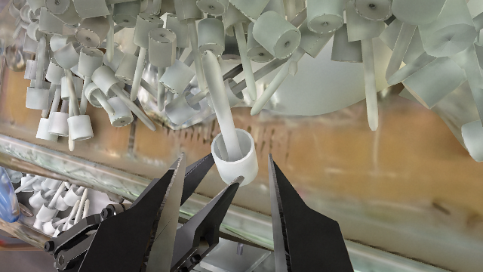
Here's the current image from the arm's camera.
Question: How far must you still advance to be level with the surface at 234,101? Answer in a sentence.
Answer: Along the gripper's pointing direction, the surface at 234,101 lies ahead of the fingertips by 0.134 meters.

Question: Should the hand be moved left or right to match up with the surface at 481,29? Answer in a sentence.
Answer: The side of the gripper that the surface at 481,29 is on is the right.

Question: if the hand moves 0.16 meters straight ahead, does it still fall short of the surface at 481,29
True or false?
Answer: false

